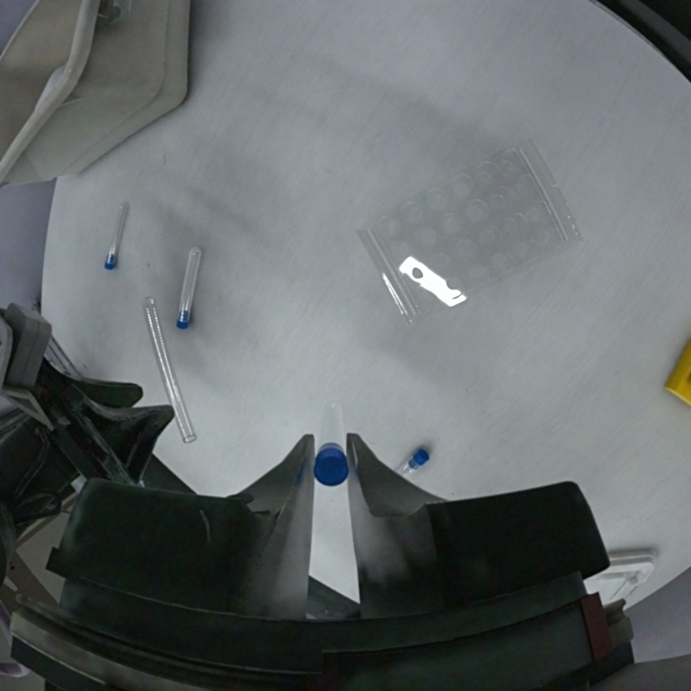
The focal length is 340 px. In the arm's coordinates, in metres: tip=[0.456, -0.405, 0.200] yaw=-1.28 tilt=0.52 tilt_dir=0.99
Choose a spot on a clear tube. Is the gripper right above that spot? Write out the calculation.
Clear tube: pixel (158, 331)
Spot straight below the gripper: (392, 336)
Error right in the image ≈ -0.250 m
Error up in the image ≈ -0.014 m
Image right, in the arm's axes = (cos(yaw), sin(yaw)) = (cos(-1.28), sin(-1.28)) = (0.287, -0.958)
Image up, in the arm's axes = (-sin(yaw), cos(yaw)) = (0.958, 0.287)
Move = error right × image right + error up × image up = -0.250 × (0.287, -0.958) + (-0.014) × (0.958, 0.287) = (-0.085, 0.235) m
New position = tip + move = (0.456, -0.405) + (-0.085, 0.235) = (0.371, -0.170) m
Distance to move = √((-0.085)² + 0.235²) = 0.250 m
Lined up (within 0.02 m)? 0.250 ≥ 0.02, so no
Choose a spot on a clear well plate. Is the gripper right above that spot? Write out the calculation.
Clear well plate: pixel (386, 257)
Spot straight below the gripper: (392, 336)
Error right in the image ≈ 0.000 m
Error up in the image ≈ 0.064 m
Image right, in the arm's axes = (cos(yaw), sin(yaw)) = (cos(-1.28), sin(-1.28)) = (0.287, -0.958)
Image up, in the arm's axes = (-sin(yaw), cos(yaw)) = (0.958, 0.287)
Move = error right × image right + error up × image up = 0.000 × (0.287, -0.958) + 0.064 × (0.958, 0.287) = (0.061, 0.018) m
New position = tip + move = (0.456, -0.405) + (0.061, 0.018) = (0.517, -0.387) m
Distance to move = √(0.061² + 0.018²) = 0.064 m
Lined up (within 0.02 m)? 0.064 ≥ 0.02, so no
